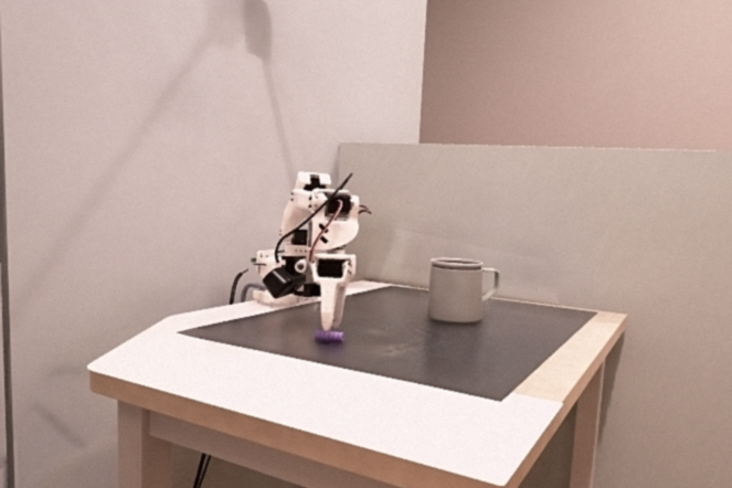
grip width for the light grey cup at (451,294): 11 cm
